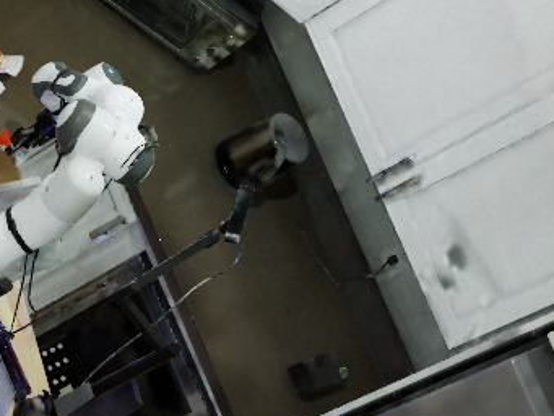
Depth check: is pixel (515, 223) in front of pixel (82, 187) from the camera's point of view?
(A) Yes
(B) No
B
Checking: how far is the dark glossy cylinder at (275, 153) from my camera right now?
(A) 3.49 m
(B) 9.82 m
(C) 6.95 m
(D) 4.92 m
D
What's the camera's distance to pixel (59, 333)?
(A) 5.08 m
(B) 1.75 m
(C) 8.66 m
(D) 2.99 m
A
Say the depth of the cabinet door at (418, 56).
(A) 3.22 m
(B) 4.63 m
B
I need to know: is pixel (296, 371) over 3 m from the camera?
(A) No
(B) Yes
B
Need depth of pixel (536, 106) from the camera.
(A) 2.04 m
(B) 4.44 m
B
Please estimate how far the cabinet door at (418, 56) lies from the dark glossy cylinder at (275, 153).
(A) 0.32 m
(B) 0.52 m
B
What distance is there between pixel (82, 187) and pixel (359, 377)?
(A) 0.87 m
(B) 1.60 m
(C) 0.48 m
B
